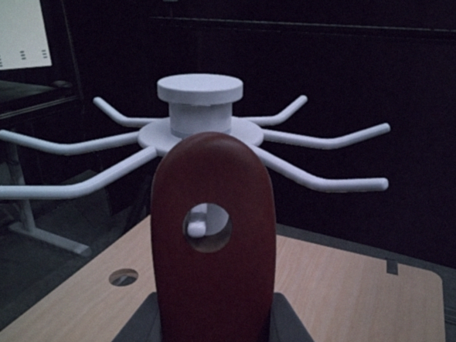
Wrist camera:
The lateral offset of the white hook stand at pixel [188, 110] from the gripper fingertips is 1 cm to the left.
